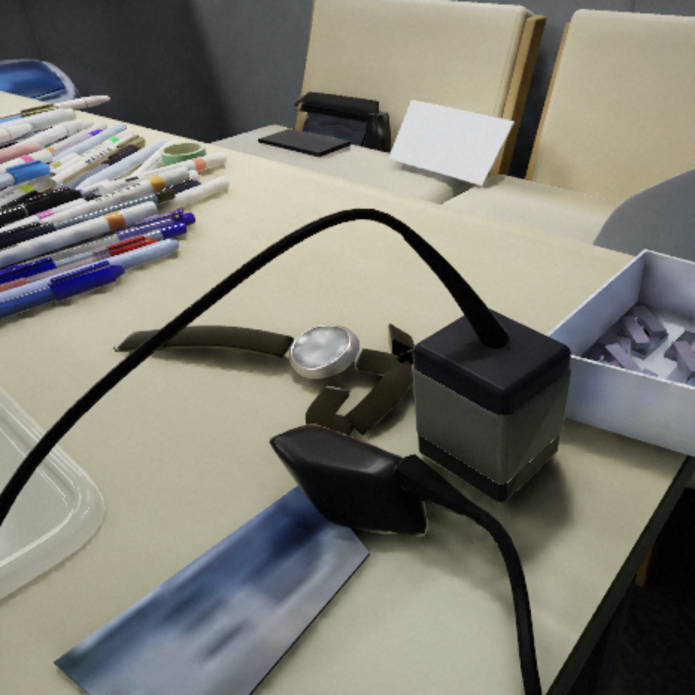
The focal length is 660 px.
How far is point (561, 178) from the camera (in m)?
1.554
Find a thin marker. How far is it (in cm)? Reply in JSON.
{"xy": [48, 243], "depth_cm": 47.4}
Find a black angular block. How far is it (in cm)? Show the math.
Location: (325, 467)
Endpoints: (277, 455), (426, 511)
Span in the image = √((426 - 277)² + (511 - 455)²) = 159 px
Real span ≈ 6.7 cm
Distance = focal length × real span / span in the image = 660 × 6.7 / 159 = 27.8 cm
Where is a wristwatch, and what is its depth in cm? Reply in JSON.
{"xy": [327, 357], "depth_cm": 35.8}
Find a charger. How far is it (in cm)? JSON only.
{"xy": [495, 413], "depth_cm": 25.4}
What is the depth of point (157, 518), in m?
0.286
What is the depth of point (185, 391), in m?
0.359
